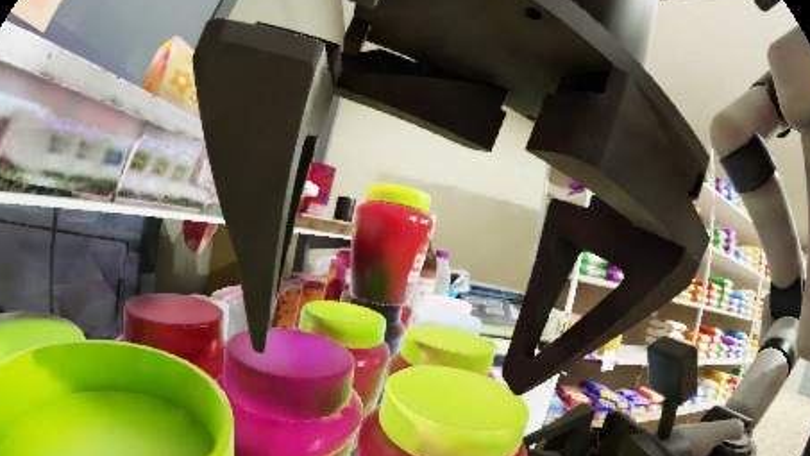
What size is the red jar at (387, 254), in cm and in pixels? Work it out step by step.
Real span ≈ 12.3 cm
Endpoints: (379, 303), (396, 204)
Apparent span = √((396 - 379)² + (303 - 204)²) = 100 px
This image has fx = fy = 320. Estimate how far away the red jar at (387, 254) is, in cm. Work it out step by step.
Distance = focal length × real span / apparent span = 320 × 12.3 / 100 = 39.4 cm
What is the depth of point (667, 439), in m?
0.164
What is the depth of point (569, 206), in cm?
11.3
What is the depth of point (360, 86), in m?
0.079
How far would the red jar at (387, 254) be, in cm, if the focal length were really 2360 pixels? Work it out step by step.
Distance = focal length × real span / apparent span = 2360 × 12.3 / 100 = 290.3 cm
